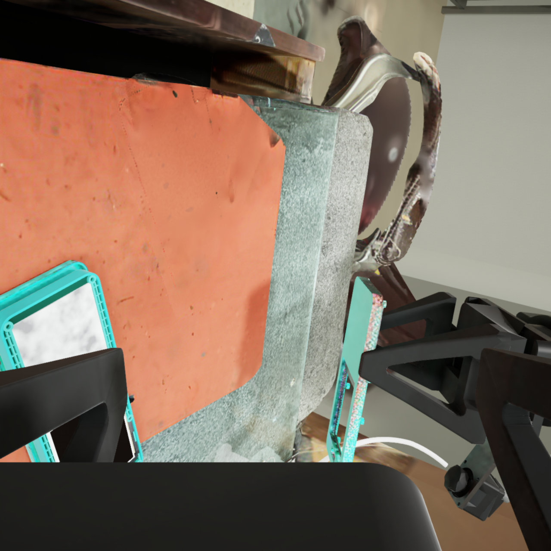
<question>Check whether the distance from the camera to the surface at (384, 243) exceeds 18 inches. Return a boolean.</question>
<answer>true</answer>
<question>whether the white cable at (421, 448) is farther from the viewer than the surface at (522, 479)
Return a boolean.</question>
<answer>true</answer>
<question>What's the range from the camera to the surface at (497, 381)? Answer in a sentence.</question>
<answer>The z-distance from the camera to the surface at (497, 381) is 0.117 meters.</answer>
